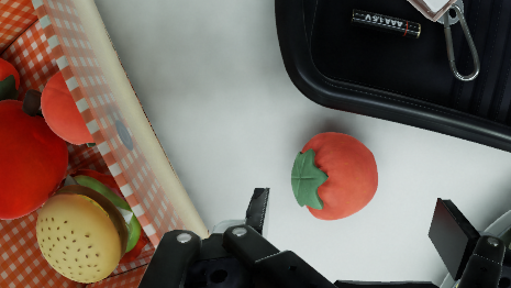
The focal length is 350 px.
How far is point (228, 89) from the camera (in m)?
0.222
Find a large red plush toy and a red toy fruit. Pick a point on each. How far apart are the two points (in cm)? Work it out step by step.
Large red plush toy: pixel (11, 154), depth: about 16.6 cm
Red toy fruit: pixel (321, 169), depth: about 19.5 cm
Gap across the image: about 18.3 cm
Depth gap = 19.5 - 16.6 = 2.9 cm
Straight-line distance = sqrt(gap across the image^2 + depth gap^2) = sqrt(18.3^2 + 2.9^2) = 18.5 cm
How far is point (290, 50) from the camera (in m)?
0.182
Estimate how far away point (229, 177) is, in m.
0.246
